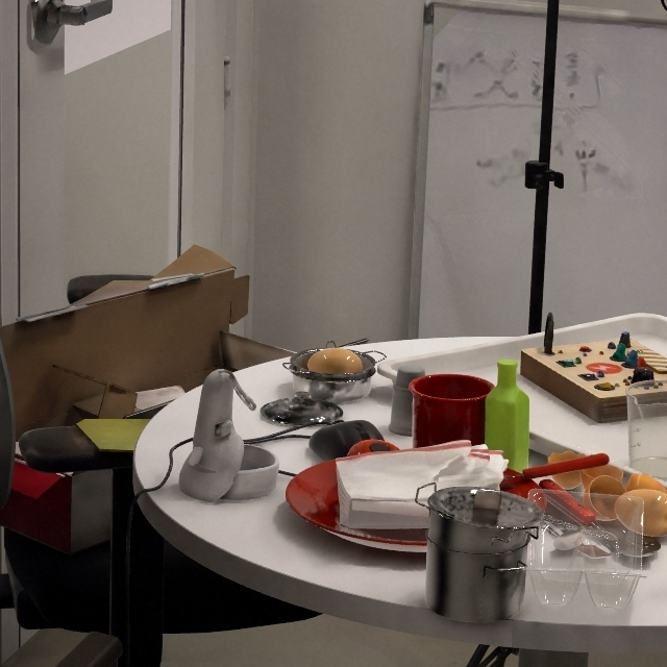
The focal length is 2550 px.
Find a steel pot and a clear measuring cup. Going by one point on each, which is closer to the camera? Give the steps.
Steel pot: at (447, 584), depth ≈ 227.4 cm
Clear measuring cup: at (665, 450), depth ≈ 264.8 cm
Depths: 227.4 < 264.8
Answer: steel pot
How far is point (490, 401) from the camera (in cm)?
263.7
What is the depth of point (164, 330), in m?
3.32
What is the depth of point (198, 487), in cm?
254.2
